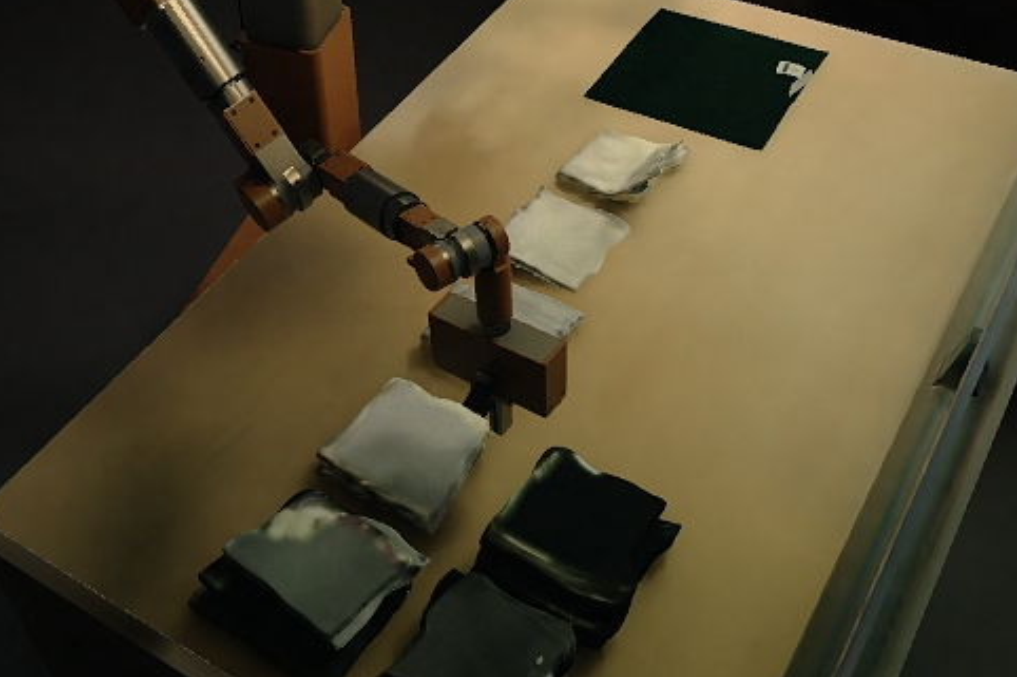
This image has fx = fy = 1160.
What would you say the width of the folded black towel at pixel (583, 551) is, in m?

Close to 0.15 m.

Find the depth of the folded black towel at pixel (583, 551). Answer in m.

1.27 m.

What's the z-distance of the folded white towel at pixel (534, 230) from the camera, in m?

Maybe 1.68 m.

